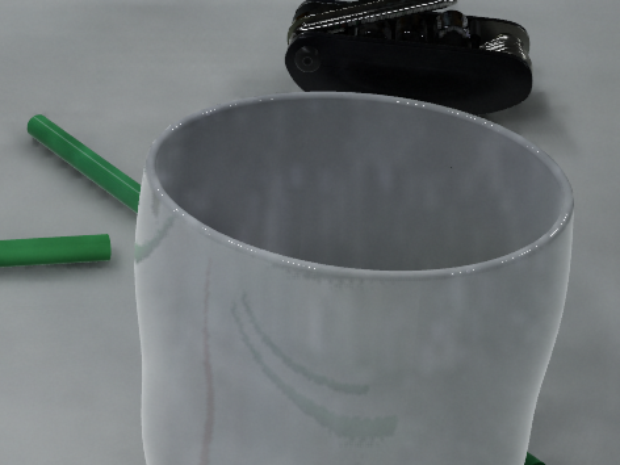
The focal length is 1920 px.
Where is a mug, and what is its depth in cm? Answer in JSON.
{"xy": [284, 230], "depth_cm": 45.6}
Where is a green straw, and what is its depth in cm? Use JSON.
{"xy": [40, 124], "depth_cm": 64.8}
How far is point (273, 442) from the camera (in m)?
0.39
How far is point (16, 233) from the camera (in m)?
0.59
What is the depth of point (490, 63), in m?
0.68
